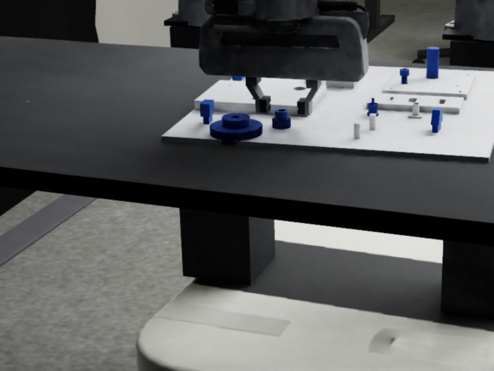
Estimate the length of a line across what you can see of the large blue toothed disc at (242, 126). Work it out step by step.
Physical span ≈ 6.3 cm
Edges: (209, 126), (262, 126)
Span in the image = 262 − 209 = 53 px
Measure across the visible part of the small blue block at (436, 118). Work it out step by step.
Physical span ≈ 2.9 cm
Edges: (435, 132), (438, 108)
Span in the image = √((438 − 435)² + (132 − 108)²) = 24 px
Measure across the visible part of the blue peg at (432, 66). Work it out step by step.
Physical span ≈ 4.3 cm
Edges: (432, 79), (433, 47)
Span in the image = √((433 − 432)² + (79 − 47)²) = 32 px
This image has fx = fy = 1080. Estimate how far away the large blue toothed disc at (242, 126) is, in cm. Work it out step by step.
Depth = focal length × physical span ÷ span in the image = 1080 × 6.3 ÷ 53 = 128.4 cm
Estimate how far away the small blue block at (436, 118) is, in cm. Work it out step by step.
Depth = focal length × physical span ÷ span in the image = 1080 × 2.9 ÷ 24 = 130.5 cm
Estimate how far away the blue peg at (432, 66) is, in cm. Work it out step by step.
Depth = focal length × physical span ÷ span in the image = 1080 × 4.3 ÷ 32 = 145.1 cm
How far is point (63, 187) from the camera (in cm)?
120.3
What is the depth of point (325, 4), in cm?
124.3
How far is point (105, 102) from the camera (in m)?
1.465
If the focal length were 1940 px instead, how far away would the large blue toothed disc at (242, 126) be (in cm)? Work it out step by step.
Depth = focal length × physical span ÷ span in the image = 1940 × 6.3 ÷ 53 = 230.6 cm
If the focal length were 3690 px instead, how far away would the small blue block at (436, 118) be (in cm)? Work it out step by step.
Depth = focal length × physical span ÷ span in the image = 3690 × 2.9 ÷ 24 = 445.9 cm
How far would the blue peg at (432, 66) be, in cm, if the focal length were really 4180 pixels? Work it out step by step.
Depth = focal length × physical span ÷ span in the image = 4180 × 4.3 ÷ 32 = 561.7 cm
